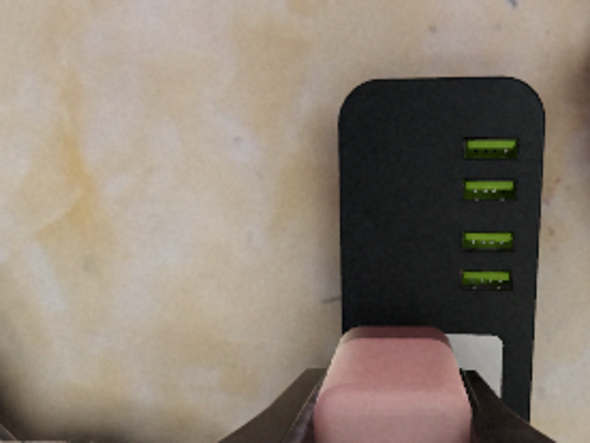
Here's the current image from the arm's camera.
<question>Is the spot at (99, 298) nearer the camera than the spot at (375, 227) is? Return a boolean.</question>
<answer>False</answer>
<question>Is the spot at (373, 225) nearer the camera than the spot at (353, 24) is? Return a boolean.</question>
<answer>True</answer>
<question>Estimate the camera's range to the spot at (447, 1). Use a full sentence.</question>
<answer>The spot at (447, 1) appears at a camera distance of 6.5 in.</answer>
